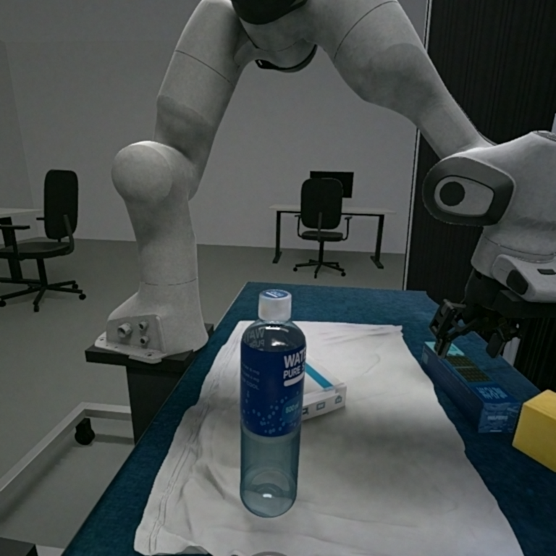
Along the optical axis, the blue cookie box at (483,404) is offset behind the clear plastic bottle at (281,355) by 0.18 metres.
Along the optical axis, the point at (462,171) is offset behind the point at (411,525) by 0.07 metres.
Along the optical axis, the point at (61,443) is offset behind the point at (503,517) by 1.02 metres.
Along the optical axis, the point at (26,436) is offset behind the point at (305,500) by 1.04 metres.
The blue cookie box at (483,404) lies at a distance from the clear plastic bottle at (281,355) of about 0.36 metres.
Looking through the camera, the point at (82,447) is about 1.36 metres away.
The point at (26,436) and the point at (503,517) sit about 1.73 metres from each other.
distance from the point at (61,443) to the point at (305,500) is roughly 1.44 metres
